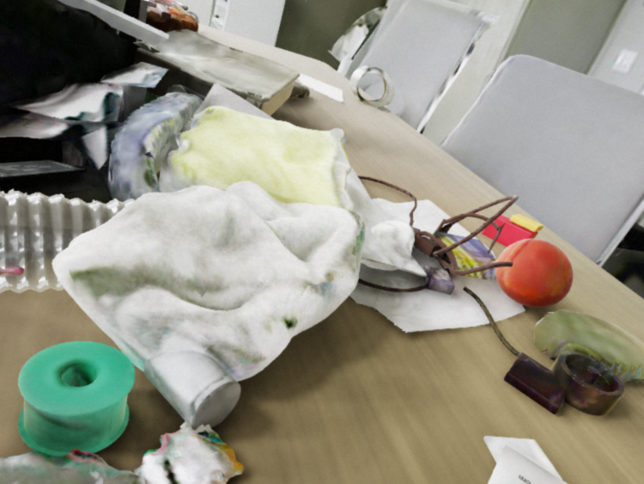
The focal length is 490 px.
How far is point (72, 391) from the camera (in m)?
0.214
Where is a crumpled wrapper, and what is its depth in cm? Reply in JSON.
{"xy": [206, 465], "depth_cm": 23.3}
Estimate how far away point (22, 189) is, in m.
0.352
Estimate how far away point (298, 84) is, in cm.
104.9
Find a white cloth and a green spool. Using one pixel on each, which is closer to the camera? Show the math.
White cloth: pixel (272, 267), depth ≈ 30.1 cm
Green spool: pixel (83, 393), depth ≈ 21.5 cm
Depths: 21.5 < 30.1
Answer: green spool
